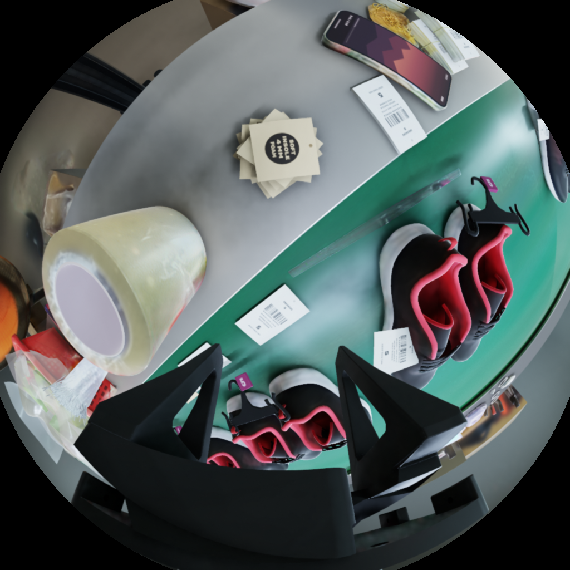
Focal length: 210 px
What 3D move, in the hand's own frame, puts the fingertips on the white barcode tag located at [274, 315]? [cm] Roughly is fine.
1 left, 5 down and 12 forward
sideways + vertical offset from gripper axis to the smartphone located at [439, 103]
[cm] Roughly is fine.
17 right and 21 up
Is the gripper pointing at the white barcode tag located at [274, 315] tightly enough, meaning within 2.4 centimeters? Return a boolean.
false
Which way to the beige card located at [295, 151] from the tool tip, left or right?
right
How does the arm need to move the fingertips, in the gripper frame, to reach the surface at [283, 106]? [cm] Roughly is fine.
0 right, 17 up and 11 forward
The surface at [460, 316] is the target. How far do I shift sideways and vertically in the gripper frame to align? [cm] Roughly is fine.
21 right and 3 down
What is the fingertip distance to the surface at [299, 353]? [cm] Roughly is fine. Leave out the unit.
17
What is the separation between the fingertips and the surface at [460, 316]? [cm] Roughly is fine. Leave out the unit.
22
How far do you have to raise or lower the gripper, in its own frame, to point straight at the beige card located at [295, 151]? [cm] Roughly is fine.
12 up
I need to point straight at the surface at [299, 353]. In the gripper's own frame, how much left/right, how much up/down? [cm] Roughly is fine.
2 right and 12 down
